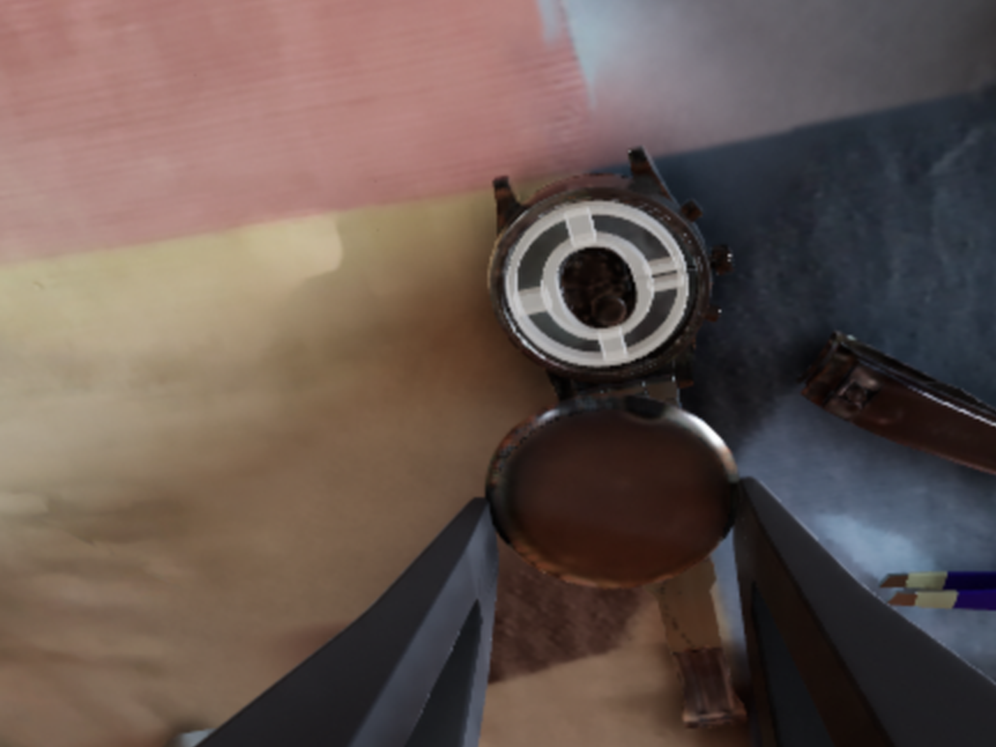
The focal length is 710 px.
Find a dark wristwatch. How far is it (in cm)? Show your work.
Pixel: (565, 378)
Edges: (490, 267), (711, 278)
Size in pixels = √((711 - 490)² + (278 - 267)²) = 221 px
True size ≈ 4.3 cm
Depth = focal length · true size / size in pixels = 710 · 4.3 / 221 = 13.8 cm
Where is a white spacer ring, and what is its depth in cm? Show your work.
Pixel: (632, 253)
Edges: (506, 283), (688, 283)
Size in pixels = 688 - 506 = 182 px
True size ≈ 3.6 cm
Depth = focal length · true size / size in pixels = 710 · 3.6 / 182 = 14.0 cm
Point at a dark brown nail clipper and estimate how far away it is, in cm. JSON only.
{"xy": [883, 403], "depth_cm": 14.8}
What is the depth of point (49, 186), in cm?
14.4
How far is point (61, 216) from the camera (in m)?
0.147
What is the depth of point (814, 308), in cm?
15.2
